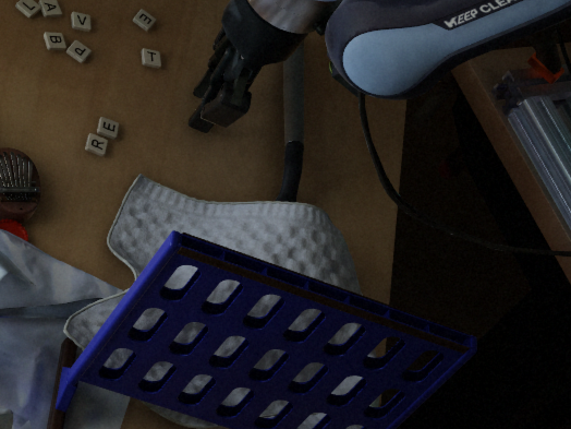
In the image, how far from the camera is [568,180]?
1903 millimetres

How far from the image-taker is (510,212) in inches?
78.03

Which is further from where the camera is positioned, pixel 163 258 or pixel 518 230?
pixel 518 230

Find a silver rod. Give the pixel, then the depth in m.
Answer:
[294, 79], 1.785 m

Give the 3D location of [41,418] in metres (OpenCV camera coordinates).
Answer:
(-0.197, 0.165, 1.463)

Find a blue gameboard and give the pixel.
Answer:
(299, 293)

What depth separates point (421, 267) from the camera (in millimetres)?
2820

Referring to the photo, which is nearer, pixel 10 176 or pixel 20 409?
pixel 20 409

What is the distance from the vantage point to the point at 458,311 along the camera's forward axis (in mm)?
2804

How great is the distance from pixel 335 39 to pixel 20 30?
375 millimetres

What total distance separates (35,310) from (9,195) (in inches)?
4.20

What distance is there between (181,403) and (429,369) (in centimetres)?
20.6

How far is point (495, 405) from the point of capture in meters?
2.046

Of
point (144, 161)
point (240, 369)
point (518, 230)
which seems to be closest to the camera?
point (240, 369)

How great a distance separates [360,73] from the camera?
1.454 m

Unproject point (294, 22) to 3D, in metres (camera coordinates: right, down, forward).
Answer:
(0.008, -0.167, 1.562)

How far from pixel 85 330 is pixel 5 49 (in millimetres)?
319

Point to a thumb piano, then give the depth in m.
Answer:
(5,177), 1.561 m

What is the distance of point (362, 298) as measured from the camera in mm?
1360

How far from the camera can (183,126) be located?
1719mm
